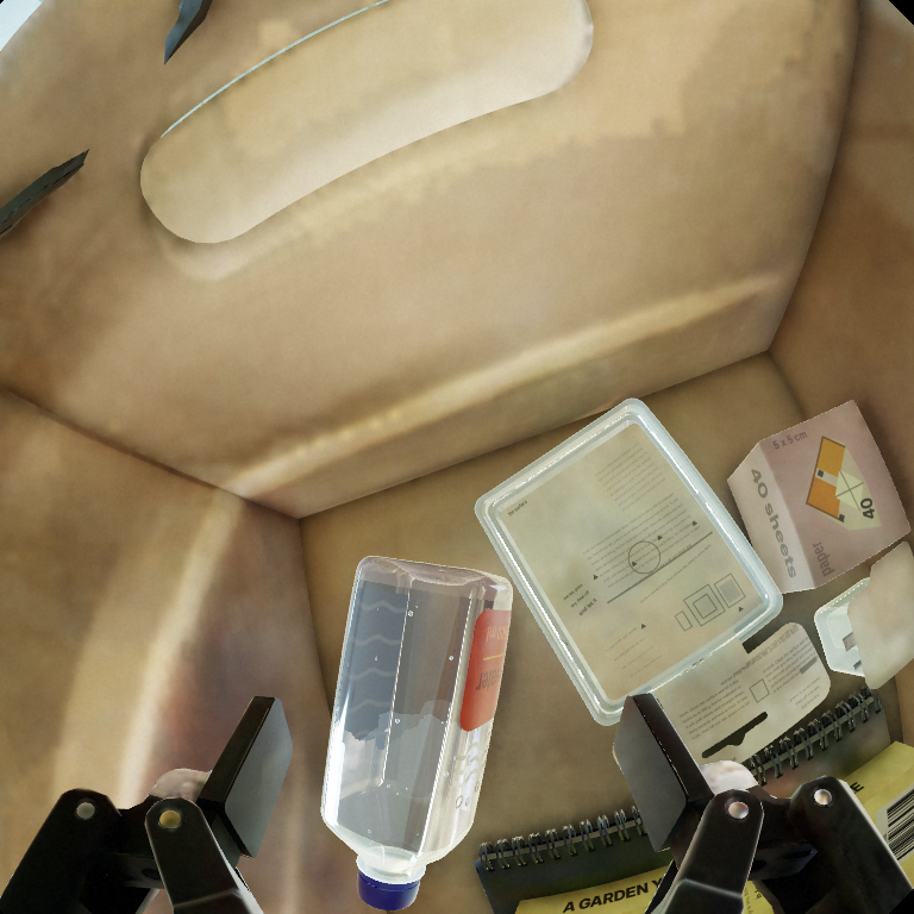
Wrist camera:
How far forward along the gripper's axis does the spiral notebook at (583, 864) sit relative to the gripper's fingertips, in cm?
Something like 0.7 cm.
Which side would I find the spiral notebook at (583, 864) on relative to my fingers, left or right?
Right!
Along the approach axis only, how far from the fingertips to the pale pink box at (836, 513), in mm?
About 19 mm, forward only.
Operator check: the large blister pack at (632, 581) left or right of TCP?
The large blister pack at (632, 581)? right.
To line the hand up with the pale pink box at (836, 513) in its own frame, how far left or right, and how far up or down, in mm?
Shift 146 mm right and 42 mm up.
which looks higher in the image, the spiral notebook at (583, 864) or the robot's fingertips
The robot's fingertips are higher in the image.
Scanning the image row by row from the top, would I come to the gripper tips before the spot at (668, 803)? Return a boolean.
True.
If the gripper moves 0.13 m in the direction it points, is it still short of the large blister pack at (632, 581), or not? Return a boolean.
False
